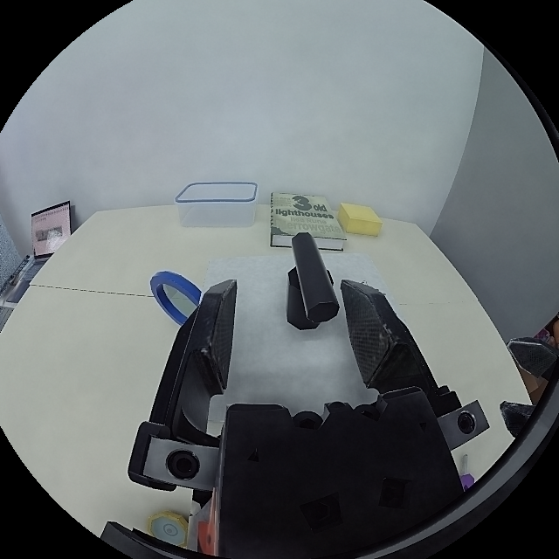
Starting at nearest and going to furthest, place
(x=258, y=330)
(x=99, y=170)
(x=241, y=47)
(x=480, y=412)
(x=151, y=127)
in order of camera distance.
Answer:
(x=480, y=412)
(x=258, y=330)
(x=241, y=47)
(x=151, y=127)
(x=99, y=170)

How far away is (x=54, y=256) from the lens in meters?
0.385

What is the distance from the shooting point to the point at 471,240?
1.848ft

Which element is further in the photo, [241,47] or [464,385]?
[241,47]

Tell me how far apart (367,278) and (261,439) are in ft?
0.483

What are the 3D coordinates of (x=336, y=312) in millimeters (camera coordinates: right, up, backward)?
(23, -13, -86)

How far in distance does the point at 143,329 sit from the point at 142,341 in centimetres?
2.3

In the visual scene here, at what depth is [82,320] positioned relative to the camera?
27.2 cm

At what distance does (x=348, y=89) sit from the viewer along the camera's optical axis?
415 millimetres

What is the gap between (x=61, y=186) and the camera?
20.75 inches

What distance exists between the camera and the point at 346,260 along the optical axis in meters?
0.167

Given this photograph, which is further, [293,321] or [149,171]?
[149,171]

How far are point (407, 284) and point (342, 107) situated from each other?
501 millimetres

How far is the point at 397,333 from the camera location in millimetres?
60

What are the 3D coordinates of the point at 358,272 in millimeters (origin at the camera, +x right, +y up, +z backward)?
(60, 5, -156)

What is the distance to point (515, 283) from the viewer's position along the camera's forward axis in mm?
413

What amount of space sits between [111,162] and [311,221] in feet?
2.344
